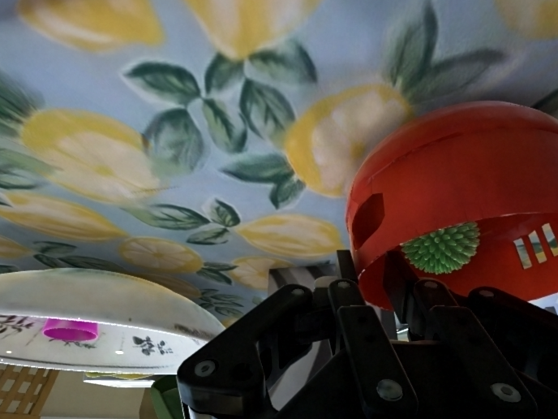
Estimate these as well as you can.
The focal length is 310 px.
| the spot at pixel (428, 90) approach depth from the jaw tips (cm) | 1 |
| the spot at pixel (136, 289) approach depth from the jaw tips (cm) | 9 |
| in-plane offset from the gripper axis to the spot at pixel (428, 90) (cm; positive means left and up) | (-2, 9) |
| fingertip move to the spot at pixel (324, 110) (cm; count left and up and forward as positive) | (2, 8, 2) |
